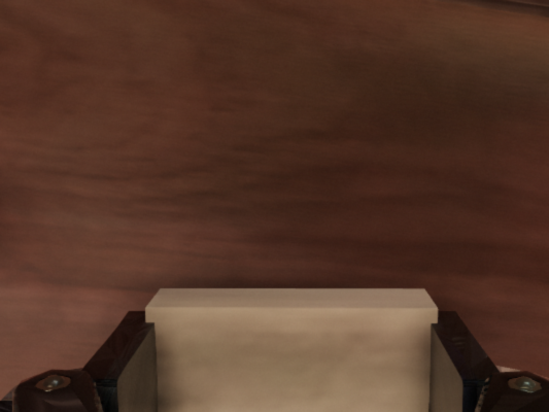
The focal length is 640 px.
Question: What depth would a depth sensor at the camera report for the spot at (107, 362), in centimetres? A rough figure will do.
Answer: ~11 centimetres

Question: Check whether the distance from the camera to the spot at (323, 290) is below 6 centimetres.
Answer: no

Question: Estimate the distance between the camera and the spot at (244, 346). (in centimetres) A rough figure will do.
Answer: ~13 centimetres

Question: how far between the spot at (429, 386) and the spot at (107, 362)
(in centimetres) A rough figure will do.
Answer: ~7 centimetres

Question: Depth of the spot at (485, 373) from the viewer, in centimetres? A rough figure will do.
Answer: ~11 centimetres

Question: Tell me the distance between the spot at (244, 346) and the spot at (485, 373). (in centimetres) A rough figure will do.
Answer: ~5 centimetres

